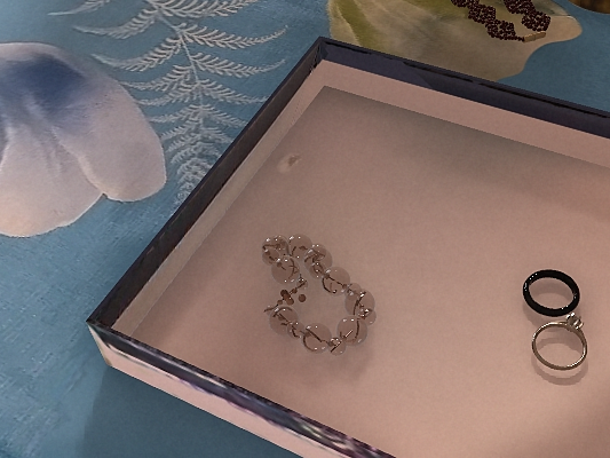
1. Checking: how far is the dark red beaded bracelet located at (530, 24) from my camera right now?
453 millimeters.
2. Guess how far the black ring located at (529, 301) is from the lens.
333 millimeters.
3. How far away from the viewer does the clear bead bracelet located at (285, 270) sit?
337 millimeters.
